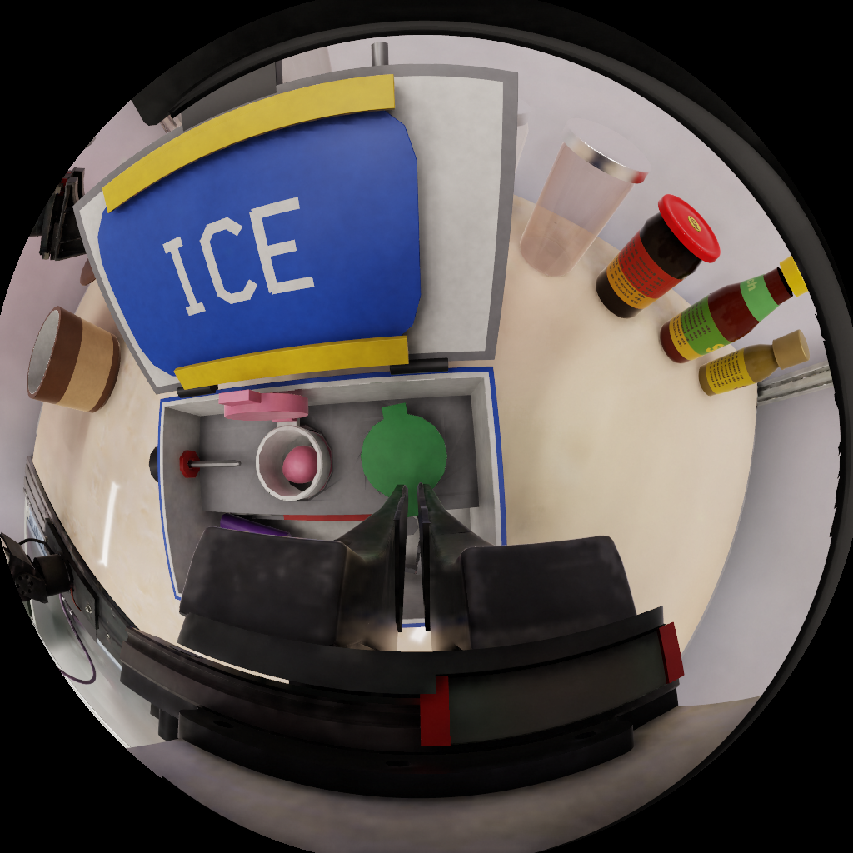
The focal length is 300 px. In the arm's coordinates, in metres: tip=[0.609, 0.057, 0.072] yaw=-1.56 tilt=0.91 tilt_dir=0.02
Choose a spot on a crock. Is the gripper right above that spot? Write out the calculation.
Crock: pixel (92, 368)
Spot straight below the gripper: (414, 479)
Offset right in the image ≈ -0.384 m
Offset up in the image ≈ 0.099 m
Image right, in the arm's axes = (cos(yaw), sin(yaw)) = (cos(-1.56), sin(-1.56)) = (0.011, -1.000)
Image up, in the arm's axes = (-sin(yaw), cos(yaw)) = (1.000, 0.011)
Move = offset right * image right + offset up * image up = -0.384 * (0.011, -1.000) + 0.099 * (1.000, 0.011) = (0.095, 0.385) m
New position = tip + move = (0.609, 0.057) + (0.095, 0.385) = (0.704, 0.442) m
Distance to move = sqrt(0.095^2 + 0.385^2) = 0.397 m
Lined up (within 0.02 m)? 0.397 >= 0.02, so no
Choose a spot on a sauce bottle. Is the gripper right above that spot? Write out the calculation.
Sauce bottle: pixel (739, 305)
Spot straight below the gripper: (414, 479)
Offset right in the image ≈ 0.272 m
Offset up in the image ≈ 0.130 m
Image right, in the arm's axes = (cos(yaw), sin(yaw)) = (cos(-1.56), sin(-1.56)) = (0.011, -1.000)
Image up, in the arm's axes = (-sin(yaw), cos(yaw)) = (1.000, 0.011)
Move = offset right * image right + offset up * image up = 0.272 * (0.011, -1.000) + 0.130 * (1.000, 0.011) = (0.133, -0.271) m
New position = tip + move = (0.609, 0.057) + (0.133, -0.271) = (0.742, -0.214) m
Distance to move = sqrt(0.133^2 + (-0.271)^2) = 0.302 m
Lined up (within 0.02 m)? 0.302 >= 0.02, so no
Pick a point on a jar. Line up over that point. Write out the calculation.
Jar: pixel (655, 241)
Spot straight below the gripper: (414, 479)
Offset right in the image ≈ 0.187 m
Offset up in the image ≈ 0.175 m
Image right, in the arm's axes = (cos(yaw), sin(yaw)) = (cos(-1.56), sin(-1.56)) = (0.011, -1.000)
Image up, in the arm's axes = (-sin(yaw), cos(yaw)) = (1.000, 0.011)
Move = offset right * image right + offset up * image up = 0.187 * (0.011, -1.000) + 0.175 * (1.000, 0.011) = (0.177, -0.185) m
New position = tip + move = (0.609, 0.057) + (0.177, -0.185) = (0.786, -0.128) m
Distance to move = sqrt(0.177^2 + (-0.185)^2) = 0.256 m
Lined up already (within 0.02 m)? 0.256 >= 0.02, so no
